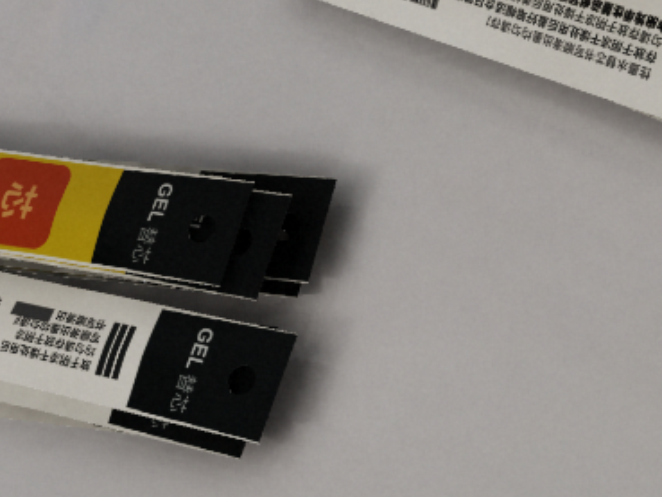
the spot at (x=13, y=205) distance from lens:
18.0in
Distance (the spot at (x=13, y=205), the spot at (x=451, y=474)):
5.0in
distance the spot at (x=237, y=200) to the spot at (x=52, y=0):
4.0in
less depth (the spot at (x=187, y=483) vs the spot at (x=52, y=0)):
the spot at (x=187, y=483)
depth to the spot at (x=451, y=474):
16.1in
